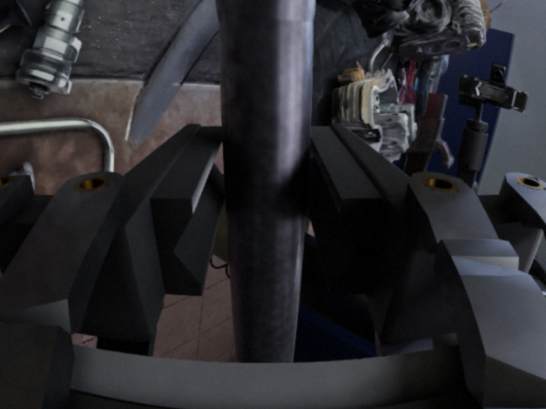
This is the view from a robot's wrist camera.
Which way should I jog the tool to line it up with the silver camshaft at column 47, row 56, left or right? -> Left.
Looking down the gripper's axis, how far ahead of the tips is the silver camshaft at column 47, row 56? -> Roughly 3.5 in.
